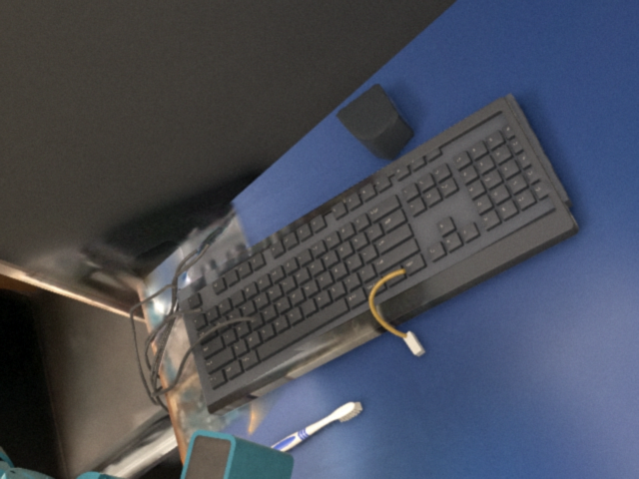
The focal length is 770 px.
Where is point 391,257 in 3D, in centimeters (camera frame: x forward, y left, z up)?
(77.6, -7.3, -1.9)

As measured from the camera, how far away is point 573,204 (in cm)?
71.8

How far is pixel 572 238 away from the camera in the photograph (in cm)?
70.7

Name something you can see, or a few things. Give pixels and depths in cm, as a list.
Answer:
- black block (375,115): 83.4 cm

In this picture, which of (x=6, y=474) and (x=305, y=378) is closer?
(x=6, y=474)

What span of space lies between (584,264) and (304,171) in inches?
14.05

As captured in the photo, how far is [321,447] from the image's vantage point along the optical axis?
30.59 inches

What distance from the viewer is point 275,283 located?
2.767ft

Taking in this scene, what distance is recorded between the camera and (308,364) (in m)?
0.799

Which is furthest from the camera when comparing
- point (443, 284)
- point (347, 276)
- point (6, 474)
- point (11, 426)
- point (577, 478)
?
point (11, 426)

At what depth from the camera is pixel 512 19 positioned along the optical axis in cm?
82.5

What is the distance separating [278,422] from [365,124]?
0.335 metres

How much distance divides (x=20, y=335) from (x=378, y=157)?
0.940m

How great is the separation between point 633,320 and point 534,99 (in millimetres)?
250

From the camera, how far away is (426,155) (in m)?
0.787

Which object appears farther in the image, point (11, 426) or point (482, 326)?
point (11, 426)

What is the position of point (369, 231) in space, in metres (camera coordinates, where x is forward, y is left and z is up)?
(0.797, -0.052, 0.009)

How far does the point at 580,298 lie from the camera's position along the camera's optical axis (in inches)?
26.95
